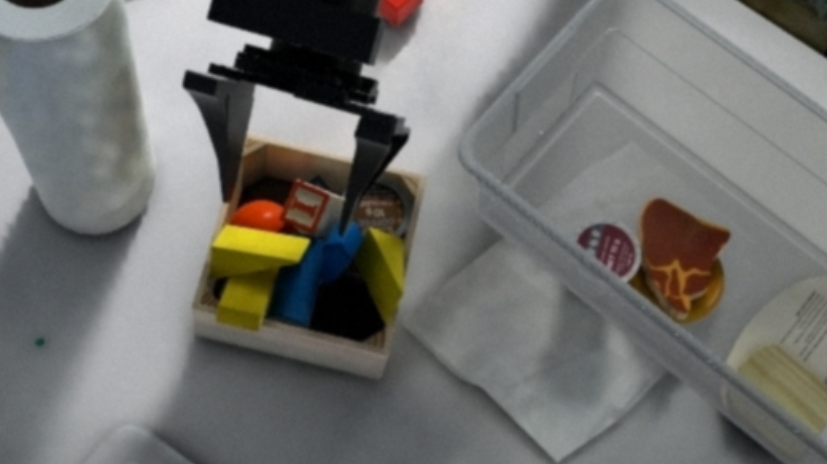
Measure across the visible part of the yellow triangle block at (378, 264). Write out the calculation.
Actual size: about 5.6 cm
Endpoints: (378, 230), (378, 311)
Apparent size = 311 - 230 = 81 px
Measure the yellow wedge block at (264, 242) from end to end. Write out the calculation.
Actual size: about 6.0 cm
Endpoints: (211, 253), (300, 236)
Apparent size = sqrt((300 - 211)^2 + (253 - 236)^2) = 91 px
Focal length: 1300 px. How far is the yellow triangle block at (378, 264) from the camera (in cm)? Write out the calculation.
Depth = focal length * actual size / apparent size = 1300 * 5.6 / 81 = 89.9 cm
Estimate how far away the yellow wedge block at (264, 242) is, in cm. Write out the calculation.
Depth = focal length * actual size / apparent size = 1300 * 6.0 / 91 = 85.7 cm
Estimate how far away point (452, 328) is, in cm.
91.8
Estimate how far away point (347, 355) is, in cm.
86.3
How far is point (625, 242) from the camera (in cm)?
90.8
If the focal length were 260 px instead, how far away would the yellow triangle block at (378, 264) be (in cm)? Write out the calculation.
Depth = focal length * actual size / apparent size = 260 * 5.6 / 81 = 18.0 cm
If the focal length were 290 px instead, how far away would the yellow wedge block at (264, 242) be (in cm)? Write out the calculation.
Depth = focal length * actual size / apparent size = 290 * 6.0 / 91 = 19.1 cm
